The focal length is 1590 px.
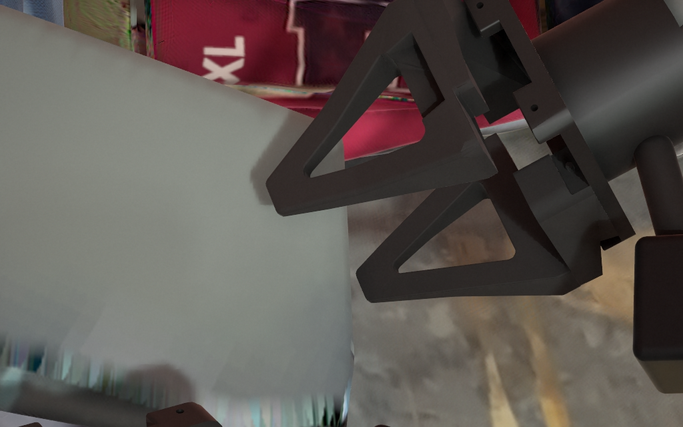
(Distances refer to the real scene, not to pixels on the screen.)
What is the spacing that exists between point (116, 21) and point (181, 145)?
1.230 ft

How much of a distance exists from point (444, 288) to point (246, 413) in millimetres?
97

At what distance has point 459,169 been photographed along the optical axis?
1.648 feet

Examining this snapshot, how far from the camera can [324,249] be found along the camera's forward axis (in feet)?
1.884

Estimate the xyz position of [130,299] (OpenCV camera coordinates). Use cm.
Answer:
(-7.5, 3.1, 56.0)

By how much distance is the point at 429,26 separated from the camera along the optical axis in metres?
0.516

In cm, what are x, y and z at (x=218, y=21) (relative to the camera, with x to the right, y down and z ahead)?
(-6.3, -9.8, 81.0)

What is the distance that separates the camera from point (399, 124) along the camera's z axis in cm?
84.5

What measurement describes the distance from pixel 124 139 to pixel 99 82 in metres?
0.027

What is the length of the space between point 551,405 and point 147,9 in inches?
11.50

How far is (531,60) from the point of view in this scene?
51.3 cm

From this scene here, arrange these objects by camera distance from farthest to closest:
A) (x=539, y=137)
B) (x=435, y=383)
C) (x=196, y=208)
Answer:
(x=435, y=383), (x=196, y=208), (x=539, y=137)

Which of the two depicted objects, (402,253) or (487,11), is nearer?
(487,11)

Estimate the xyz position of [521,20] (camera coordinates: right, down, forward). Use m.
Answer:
(0.096, -0.103, 0.848)

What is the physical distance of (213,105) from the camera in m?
0.594

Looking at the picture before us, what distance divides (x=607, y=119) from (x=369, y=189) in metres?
0.084

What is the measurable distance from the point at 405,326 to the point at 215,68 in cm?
16.7

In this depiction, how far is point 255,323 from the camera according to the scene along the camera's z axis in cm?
56.1

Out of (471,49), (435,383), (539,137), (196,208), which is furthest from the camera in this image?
(435,383)

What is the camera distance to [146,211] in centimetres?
57.5

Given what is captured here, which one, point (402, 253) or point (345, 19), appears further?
point (345, 19)

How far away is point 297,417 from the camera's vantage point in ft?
1.789

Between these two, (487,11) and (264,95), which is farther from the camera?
(264,95)
